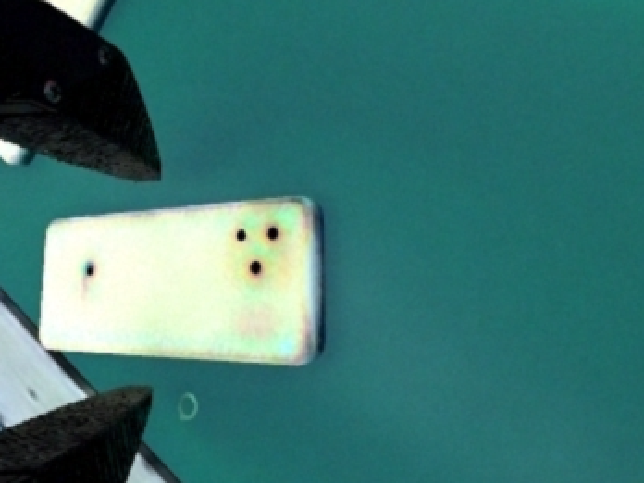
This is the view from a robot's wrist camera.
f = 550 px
Looking through the camera, the cream phone back cover at <232, 304> is about 0.18 metres away.
The estimated depth of point <234, 206> from the camera is 0.18 metres.
Looking at point <147, 402> and point <60, 443>, the one further back is point <147, 402>.
The direct distance between the cream phone back cover at <232, 304> and point <61, 141> works out to 0.07 metres.
The distance from the camera to point <200, 269> is 0.18 metres.
